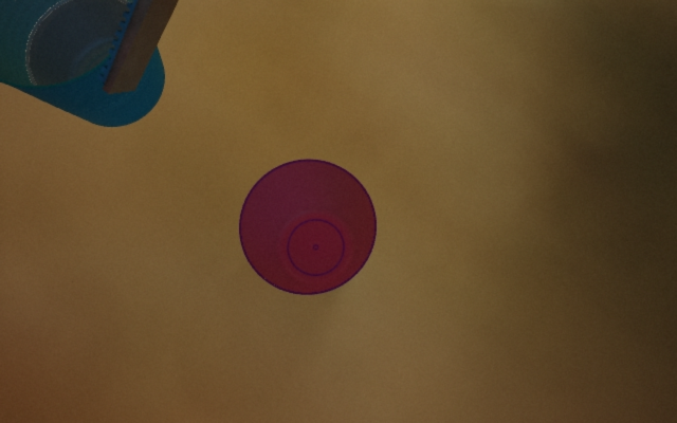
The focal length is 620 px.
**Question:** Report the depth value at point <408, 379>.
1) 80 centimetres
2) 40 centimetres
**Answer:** 2

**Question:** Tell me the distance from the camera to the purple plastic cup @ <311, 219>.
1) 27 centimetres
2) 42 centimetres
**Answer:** 2

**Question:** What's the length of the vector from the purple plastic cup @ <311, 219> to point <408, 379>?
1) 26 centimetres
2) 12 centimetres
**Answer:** 2

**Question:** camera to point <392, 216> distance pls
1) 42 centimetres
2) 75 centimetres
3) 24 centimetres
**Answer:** 1

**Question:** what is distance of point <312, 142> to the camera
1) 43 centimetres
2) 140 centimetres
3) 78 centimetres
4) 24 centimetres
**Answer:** 1

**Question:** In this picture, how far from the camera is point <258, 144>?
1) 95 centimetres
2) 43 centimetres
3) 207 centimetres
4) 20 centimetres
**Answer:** 2

